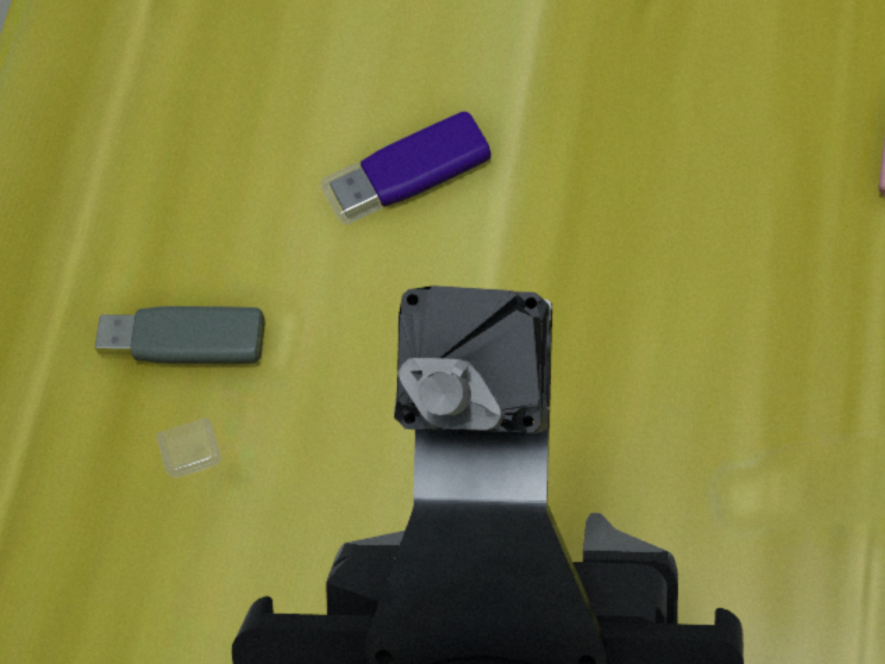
To fit around the purple usb drive at column 396, row 176, the fingers should spread 20 millimetres.
In this image, the depth of the grey usb drive at column 238, row 343 is roughly 531 millimetres.
The real-world length of the grey usb drive at column 238, row 343 comes to approximately 52 millimetres.
